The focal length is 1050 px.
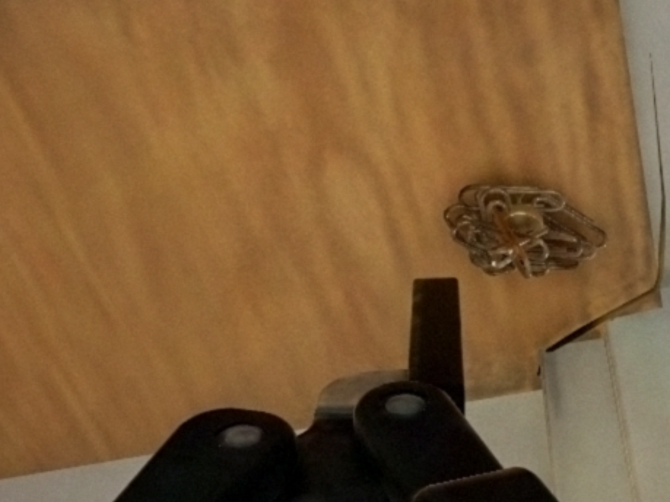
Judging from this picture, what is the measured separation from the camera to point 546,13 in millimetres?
230

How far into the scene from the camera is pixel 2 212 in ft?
0.904

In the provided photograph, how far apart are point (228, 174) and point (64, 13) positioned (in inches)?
2.08

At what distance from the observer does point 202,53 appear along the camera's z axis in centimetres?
24.3

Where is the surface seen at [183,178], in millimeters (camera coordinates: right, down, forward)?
(-38, -18, 264)

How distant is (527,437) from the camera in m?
0.285

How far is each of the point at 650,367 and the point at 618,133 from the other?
0.061m

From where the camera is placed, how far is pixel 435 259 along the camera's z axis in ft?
0.894

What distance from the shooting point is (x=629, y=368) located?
26.4 centimetres

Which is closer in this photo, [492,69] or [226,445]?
[226,445]

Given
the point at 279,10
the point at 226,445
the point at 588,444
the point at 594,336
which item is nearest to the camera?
the point at 226,445

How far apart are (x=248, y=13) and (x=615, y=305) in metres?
0.122

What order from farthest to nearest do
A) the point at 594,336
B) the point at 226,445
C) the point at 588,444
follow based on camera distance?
the point at 594,336
the point at 588,444
the point at 226,445

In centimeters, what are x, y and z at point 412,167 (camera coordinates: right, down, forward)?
(1.9, -2.0, 25.6)

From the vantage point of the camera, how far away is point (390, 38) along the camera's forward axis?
9.32 inches

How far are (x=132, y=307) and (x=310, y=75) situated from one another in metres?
0.088

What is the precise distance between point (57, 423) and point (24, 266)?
6.0cm

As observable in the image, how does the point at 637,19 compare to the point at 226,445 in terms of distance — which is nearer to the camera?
the point at 226,445

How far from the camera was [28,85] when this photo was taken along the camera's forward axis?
25.3cm

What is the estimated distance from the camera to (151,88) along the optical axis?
250 mm

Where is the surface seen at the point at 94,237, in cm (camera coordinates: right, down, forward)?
(-6.2, -0.4, 27.8)

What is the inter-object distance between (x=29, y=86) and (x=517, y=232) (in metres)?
0.121

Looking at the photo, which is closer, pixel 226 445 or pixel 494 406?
pixel 226 445
